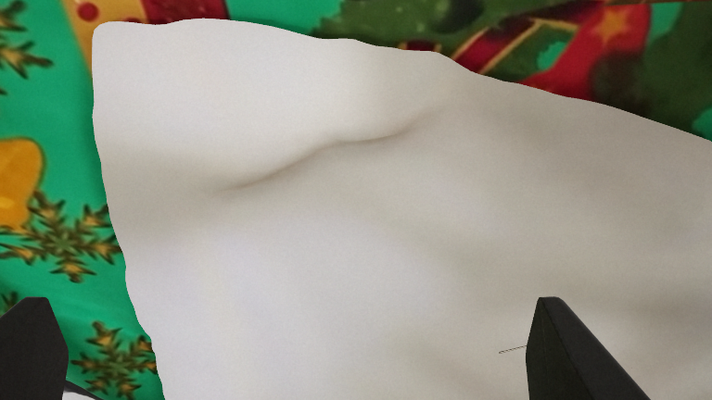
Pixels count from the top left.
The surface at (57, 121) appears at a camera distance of 0.25 metres.
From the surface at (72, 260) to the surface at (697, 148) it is 0.22 metres.
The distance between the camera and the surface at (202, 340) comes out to 0.32 metres.
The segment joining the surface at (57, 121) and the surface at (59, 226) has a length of 0.05 metres.
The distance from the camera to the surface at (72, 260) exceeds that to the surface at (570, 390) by 0.19 metres.
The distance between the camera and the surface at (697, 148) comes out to 0.25 metres.
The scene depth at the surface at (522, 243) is 0.28 metres.
